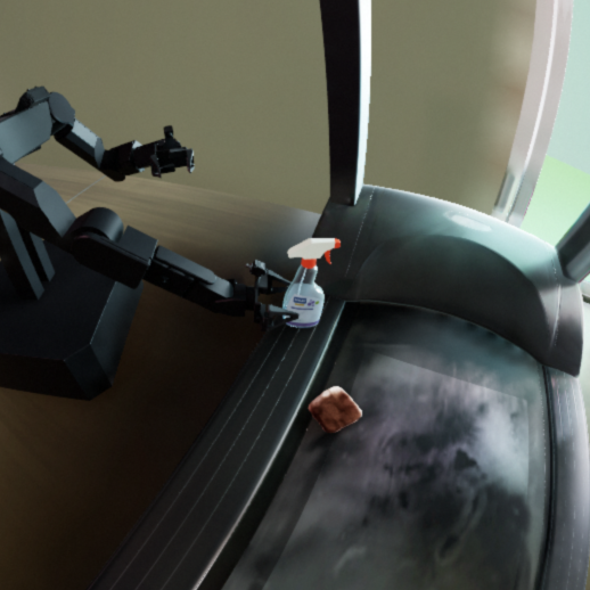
The clear spray bottle located at (302, 287) lies at a distance from the brown cream slab located at (332, 406) of about twenty-seven centimetres.
The brown cream slab located at (332, 406) is at a depth of sixty-eight centimetres.
The distance from the camera to the clear spray bottle located at (302, 287) is seventy-five centimetres.
The distance from the camera to point (153, 173) is eighty-seven centimetres.
Point (92, 215) lies at roughly fifty-nine centimetres from the camera.
